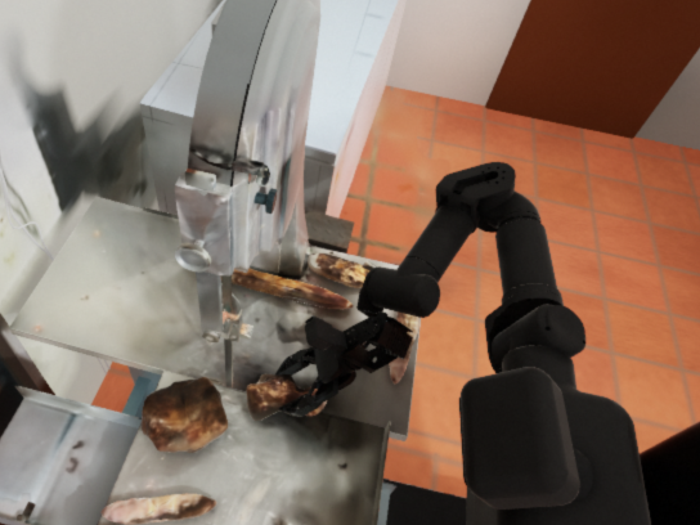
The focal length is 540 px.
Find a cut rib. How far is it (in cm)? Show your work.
Location: (169, 508)
Edge pixels: (101, 514), (216, 503)
Size in the image = sqrt((216 - 101)^2 + (514 - 503)^2) = 116 px
Real size ≈ 19.3 cm
Distance from the camera = focal length * real size / size in the image = 540 * 19.3 / 116 = 89.8 cm
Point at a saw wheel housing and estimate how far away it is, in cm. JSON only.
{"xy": [273, 93], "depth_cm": 61.1}
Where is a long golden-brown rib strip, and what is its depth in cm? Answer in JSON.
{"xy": [282, 291], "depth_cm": 122.5}
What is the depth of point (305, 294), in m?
1.224
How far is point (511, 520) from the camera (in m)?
0.647
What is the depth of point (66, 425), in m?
1.143
